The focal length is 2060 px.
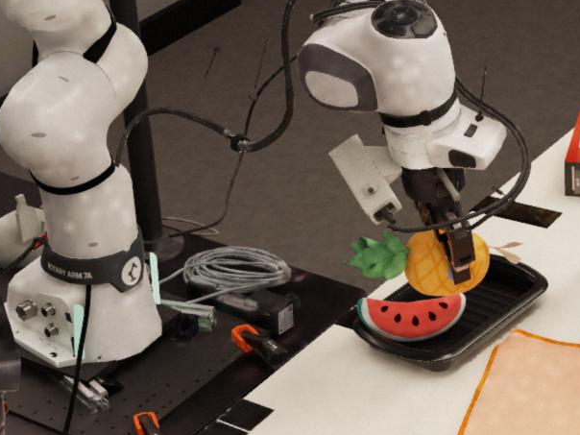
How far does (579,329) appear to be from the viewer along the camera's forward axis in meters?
2.50

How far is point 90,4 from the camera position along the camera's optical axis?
2350mm

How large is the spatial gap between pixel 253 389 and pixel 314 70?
475 millimetres

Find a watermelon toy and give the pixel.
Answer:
[442,316]

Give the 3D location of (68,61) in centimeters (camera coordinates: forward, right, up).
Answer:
(237.7, -25.6, 18.0)

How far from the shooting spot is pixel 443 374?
2.44m

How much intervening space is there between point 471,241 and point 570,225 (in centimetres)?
45.3

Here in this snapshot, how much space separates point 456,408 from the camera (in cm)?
237.7

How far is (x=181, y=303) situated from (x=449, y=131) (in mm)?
541

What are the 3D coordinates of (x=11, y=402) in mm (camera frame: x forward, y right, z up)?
(2516, -341, -227)

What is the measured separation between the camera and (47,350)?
2.54 meters

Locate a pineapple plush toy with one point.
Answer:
(418, 267)

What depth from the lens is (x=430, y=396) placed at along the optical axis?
94.61 inches

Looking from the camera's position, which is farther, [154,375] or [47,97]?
[154,375]

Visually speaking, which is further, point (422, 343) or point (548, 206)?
point (548, 206)

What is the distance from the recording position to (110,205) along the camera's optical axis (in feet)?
8.03

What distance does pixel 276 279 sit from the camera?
105.72 inches

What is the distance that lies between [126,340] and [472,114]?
0.54 m

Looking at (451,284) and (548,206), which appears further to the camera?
(548,206)

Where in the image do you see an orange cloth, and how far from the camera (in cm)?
(555,384), 240.1 cm
